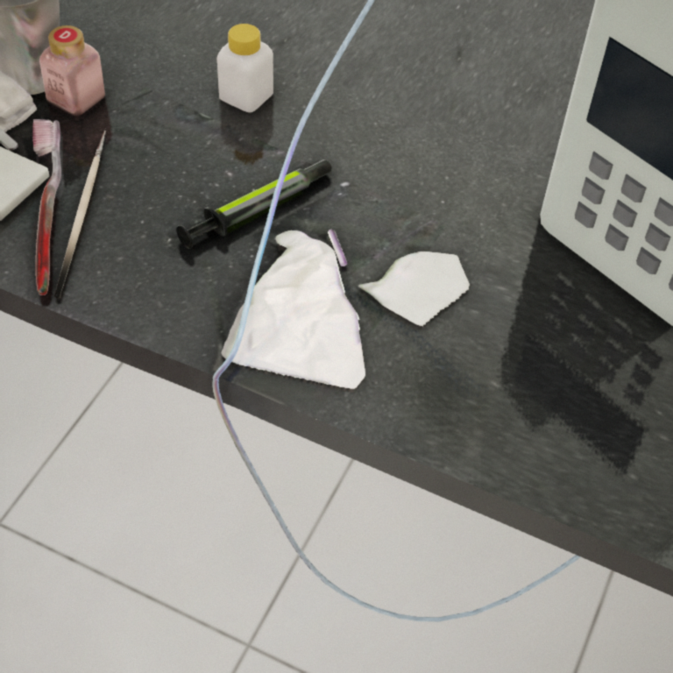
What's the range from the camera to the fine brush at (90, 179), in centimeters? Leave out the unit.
88.3

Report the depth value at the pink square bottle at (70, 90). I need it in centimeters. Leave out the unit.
91.5

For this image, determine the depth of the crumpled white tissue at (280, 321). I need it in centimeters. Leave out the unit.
80.1

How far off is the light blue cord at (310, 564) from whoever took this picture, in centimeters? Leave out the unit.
91.5

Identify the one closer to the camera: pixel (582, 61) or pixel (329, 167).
pixel (582, 61)

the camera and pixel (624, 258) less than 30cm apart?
no

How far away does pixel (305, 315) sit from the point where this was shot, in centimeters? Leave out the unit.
80.6

